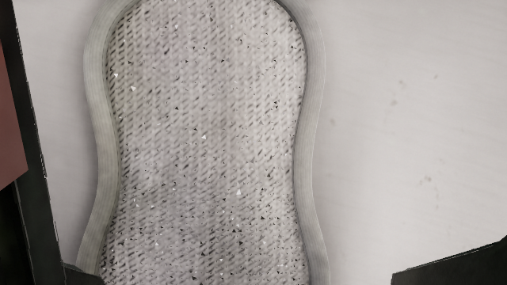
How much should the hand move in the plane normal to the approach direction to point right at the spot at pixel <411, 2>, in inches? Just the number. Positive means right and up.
+2.8, +2.6
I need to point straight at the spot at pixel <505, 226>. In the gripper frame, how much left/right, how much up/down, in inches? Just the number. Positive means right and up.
+4.4, -1.0
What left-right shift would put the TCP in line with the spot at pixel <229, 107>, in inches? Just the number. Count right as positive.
-0.3
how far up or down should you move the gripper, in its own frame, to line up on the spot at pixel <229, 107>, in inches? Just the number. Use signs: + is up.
+1.2
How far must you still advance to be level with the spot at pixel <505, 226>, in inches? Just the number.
2.0
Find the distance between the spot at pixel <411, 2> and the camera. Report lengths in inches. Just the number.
6.9
